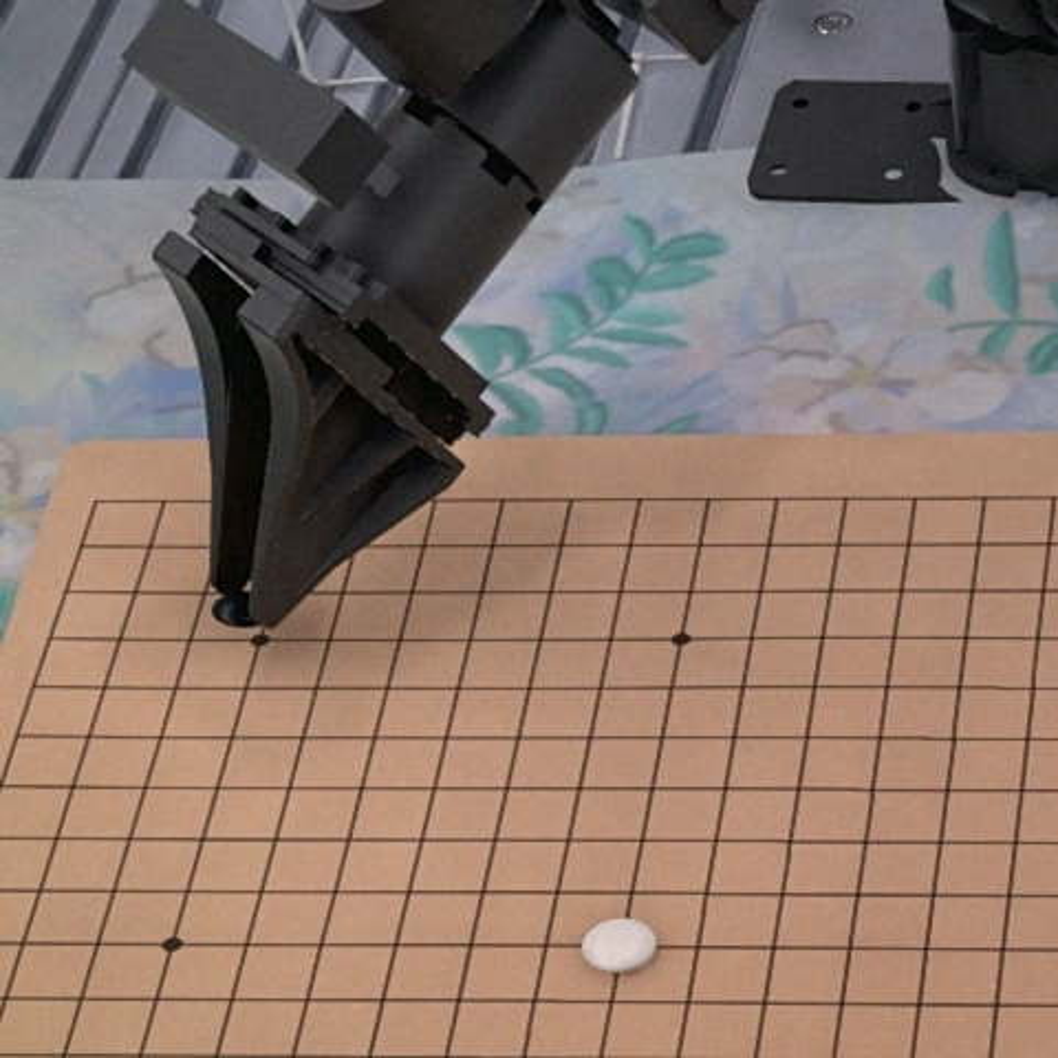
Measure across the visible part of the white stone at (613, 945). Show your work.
Real size ~ 2.2 cm
Opposite edges: (581, 945), (656, 945)
Size in the image = 656 - 581 = 75 px
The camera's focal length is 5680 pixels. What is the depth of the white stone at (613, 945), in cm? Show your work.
Depth = focal length * real size / size in the image = 5680 * 2.2 / 75 = 166.6 cm
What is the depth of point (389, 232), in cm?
173.2
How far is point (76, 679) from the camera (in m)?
1.792
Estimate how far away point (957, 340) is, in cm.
188.7
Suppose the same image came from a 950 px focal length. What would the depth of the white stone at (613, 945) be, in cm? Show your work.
Depth = focal length * real size / size in the image = 950 * 2.2 / 75 = 27.9 cm
